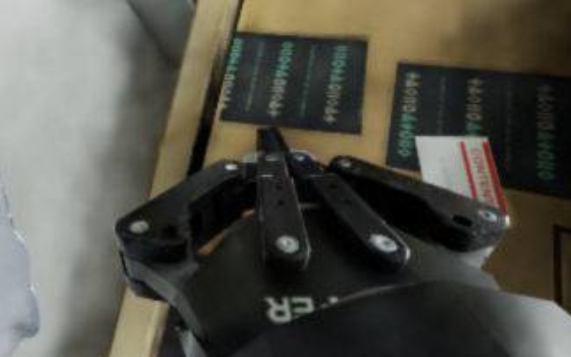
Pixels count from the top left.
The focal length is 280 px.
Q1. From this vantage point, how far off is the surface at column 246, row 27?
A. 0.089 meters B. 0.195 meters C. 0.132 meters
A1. B.

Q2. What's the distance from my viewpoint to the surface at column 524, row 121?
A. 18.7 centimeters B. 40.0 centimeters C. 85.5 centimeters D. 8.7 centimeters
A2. A.

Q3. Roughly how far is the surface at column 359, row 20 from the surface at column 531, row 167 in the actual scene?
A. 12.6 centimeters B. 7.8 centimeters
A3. A.

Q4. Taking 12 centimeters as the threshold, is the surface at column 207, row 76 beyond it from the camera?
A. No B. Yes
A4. B.

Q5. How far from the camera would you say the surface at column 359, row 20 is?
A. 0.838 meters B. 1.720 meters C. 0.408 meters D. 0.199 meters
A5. D.

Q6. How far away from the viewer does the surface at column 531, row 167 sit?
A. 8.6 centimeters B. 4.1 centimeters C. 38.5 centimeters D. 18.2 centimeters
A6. D.

